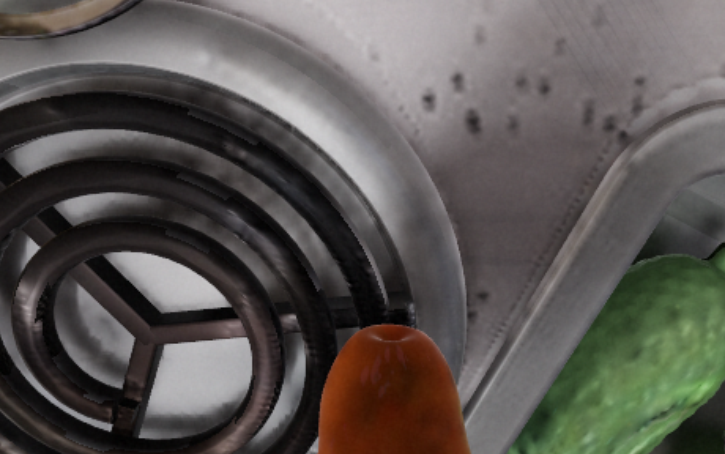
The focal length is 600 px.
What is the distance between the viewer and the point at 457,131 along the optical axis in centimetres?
12.7

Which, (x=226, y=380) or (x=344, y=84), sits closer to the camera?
(x=344, y=84)

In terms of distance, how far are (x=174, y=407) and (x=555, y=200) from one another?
0.101 meters

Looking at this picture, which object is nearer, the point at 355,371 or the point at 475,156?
the point at 355,371

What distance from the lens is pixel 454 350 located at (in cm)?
13.1

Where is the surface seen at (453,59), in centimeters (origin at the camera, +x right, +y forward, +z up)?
(1.9, 12.3, 3.4)

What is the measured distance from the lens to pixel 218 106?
123mm

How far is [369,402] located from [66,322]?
0.101m

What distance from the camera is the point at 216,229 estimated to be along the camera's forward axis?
0.131 m

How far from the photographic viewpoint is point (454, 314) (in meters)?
0.128

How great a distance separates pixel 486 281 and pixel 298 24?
68 mm

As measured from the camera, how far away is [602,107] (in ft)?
0.404

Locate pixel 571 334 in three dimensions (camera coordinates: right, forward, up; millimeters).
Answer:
(49, 136, -25)

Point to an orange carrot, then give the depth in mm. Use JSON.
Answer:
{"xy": [388, 443], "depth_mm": 64}

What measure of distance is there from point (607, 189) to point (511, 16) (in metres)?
0.041

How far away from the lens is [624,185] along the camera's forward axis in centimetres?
12.5

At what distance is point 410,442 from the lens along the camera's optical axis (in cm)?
6.4

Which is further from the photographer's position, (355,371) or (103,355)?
(103,355)
